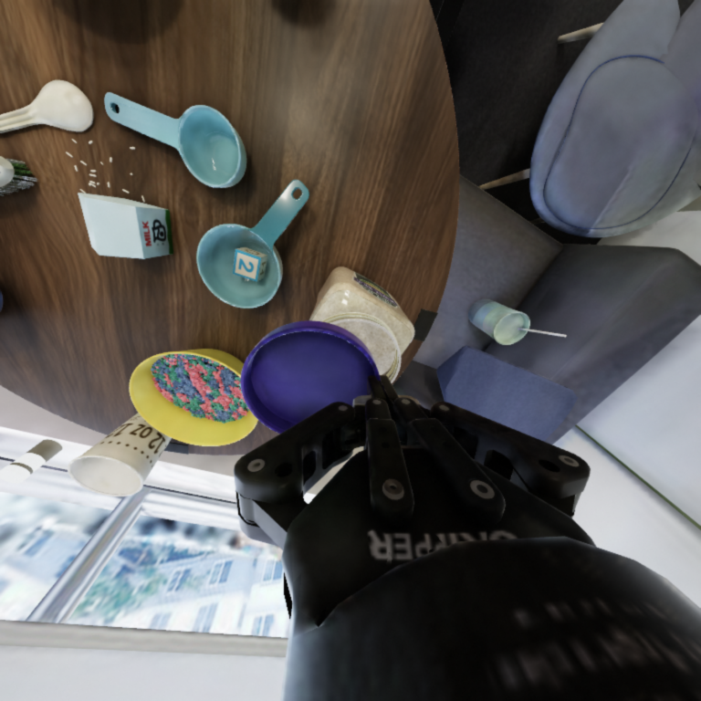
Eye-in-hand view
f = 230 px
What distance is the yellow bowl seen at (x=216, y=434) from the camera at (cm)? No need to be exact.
39

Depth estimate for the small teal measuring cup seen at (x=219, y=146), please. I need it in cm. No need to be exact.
25

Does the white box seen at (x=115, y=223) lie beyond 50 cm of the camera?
No

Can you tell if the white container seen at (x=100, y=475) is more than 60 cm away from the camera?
No

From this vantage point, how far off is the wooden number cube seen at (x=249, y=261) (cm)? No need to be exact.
28

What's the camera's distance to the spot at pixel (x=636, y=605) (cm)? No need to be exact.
3

